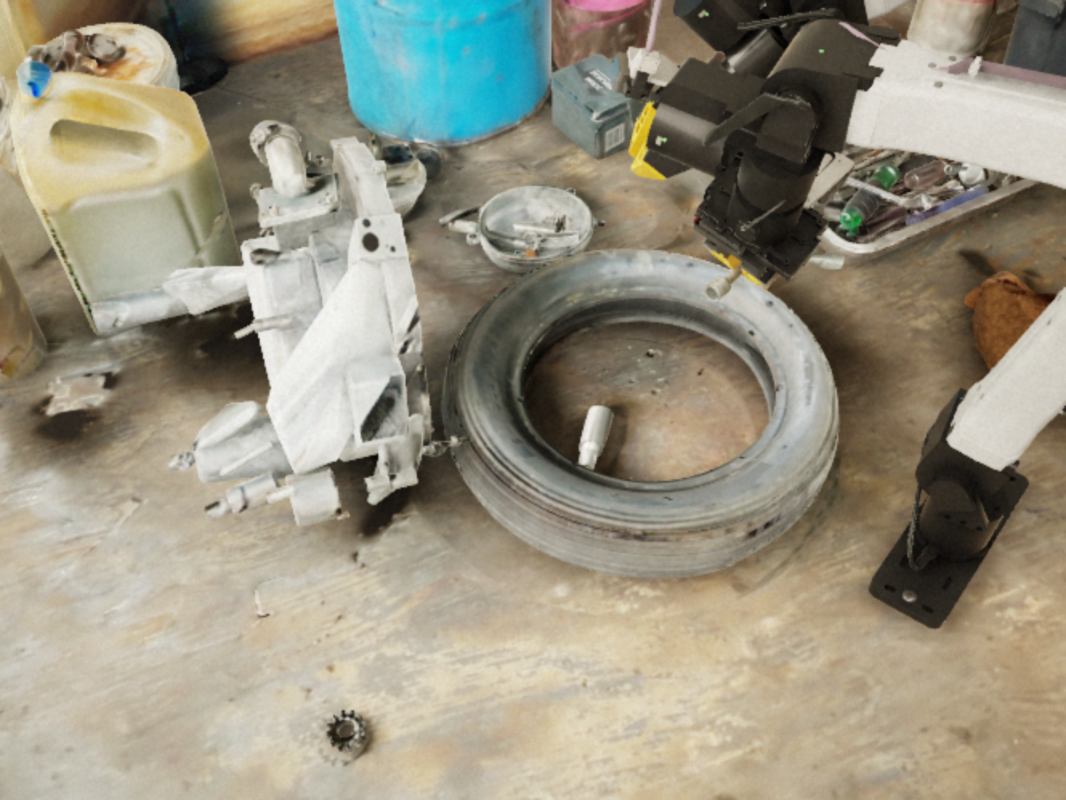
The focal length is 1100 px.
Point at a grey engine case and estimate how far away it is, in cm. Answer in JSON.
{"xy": [340, 379], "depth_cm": 96.8}
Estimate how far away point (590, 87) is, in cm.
140.0
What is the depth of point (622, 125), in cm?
140.2
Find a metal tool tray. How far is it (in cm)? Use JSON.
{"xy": [980, 204], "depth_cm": 126.1}
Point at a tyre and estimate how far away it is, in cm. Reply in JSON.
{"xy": [678, 533], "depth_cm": 98.0}
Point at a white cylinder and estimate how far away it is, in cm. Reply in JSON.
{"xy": [589, 451], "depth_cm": 111.3}
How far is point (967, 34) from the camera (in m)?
1.471
